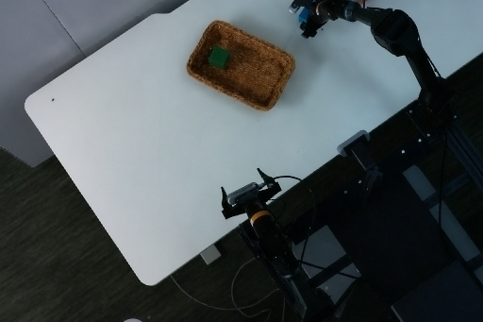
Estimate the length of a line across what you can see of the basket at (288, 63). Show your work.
True span: about 30.0 cm
Edges: (197, 43), (284, 87)
Span in pixels = sqrt((284 - 197)^2 + (87 - 43)^2) = 97 px
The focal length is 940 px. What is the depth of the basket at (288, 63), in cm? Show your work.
Distance = focal length * true span / span in pixels = 940 * 30.0 / 97 = 290.7 cm
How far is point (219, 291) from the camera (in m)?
3.475
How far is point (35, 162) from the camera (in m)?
3.528
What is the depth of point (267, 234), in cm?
235.2
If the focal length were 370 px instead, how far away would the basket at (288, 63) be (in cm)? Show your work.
Distance = focal length * true span / span in pixels = 370 * 30.0 / 97 = 114.4 cm
